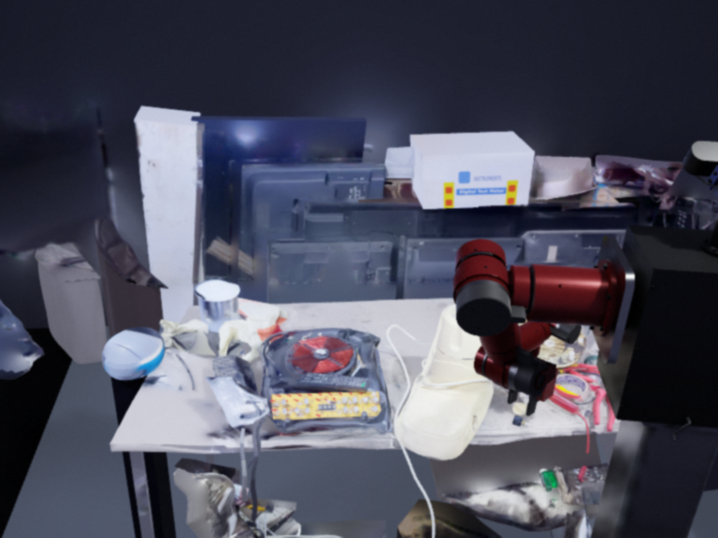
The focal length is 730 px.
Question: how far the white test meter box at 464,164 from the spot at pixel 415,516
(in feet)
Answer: Just about 5.2 ft.

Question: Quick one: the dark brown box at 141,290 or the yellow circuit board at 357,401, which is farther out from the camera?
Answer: I think the dark brown box.

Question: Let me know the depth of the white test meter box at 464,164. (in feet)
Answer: Roughly 10.5 ft.

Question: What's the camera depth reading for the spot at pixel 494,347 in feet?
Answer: I'd say 4.9 ft.

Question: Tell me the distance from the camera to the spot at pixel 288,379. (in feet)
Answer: Depth: 6.5 ft.

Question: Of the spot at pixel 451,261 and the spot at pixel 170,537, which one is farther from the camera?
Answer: The spot at pixel 451,261, it's more distant.

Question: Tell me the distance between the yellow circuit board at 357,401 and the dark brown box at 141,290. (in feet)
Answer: It comes to 5.8 ft.

